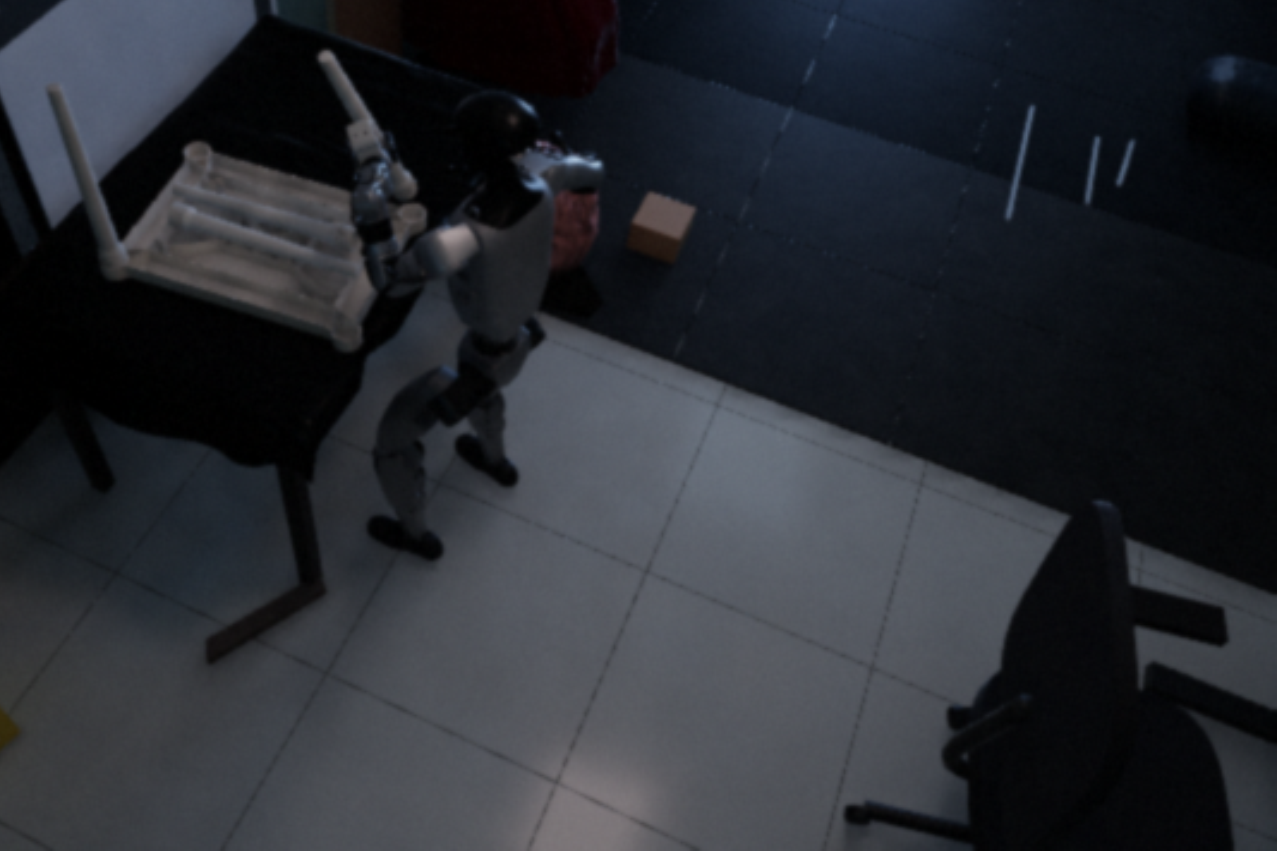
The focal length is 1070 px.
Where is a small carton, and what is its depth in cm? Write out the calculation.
Pixel: (648, 236)
Opposite edges: (650, 256), (670, 198)
Apparent size = √((670 − 650)² + (256 − 198)²) = 61 px
Physical size ≈ 19.3 cm
Depth = focal length × physical size ÷ apparent size = 1070 × 19.3 ÷ 61 = 338.5 cm
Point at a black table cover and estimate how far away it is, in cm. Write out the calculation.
Pixel: (252, 387)
Opposite edges: (4, 288), (361, 383)
Apparent size = √((361 − 4)² + (383 − 288)²) = 369 px
Physical size ≈ 75.7 cm
Depth = focal length × physical size ÷ apparent size = 1070 × 75.7 ÷ 369 = 219.5 cm
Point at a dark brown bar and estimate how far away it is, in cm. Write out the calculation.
Pixel: (240, 636)
Opposite edges: (206, 653), (323, 582)
Apparent size = √((323 − 206)² + (653 − 582)²) = 137 px
Physical size ≈ 31.4 cm
Depth = focal length × physical size ÷ apparent size = 1070 × 31.4 ÷ 137 = 245.2 cm
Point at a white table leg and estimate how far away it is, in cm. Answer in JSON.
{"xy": [334, 68], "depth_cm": 190.5}
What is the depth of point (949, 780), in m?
2.468
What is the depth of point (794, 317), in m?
3.254
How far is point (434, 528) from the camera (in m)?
2.763
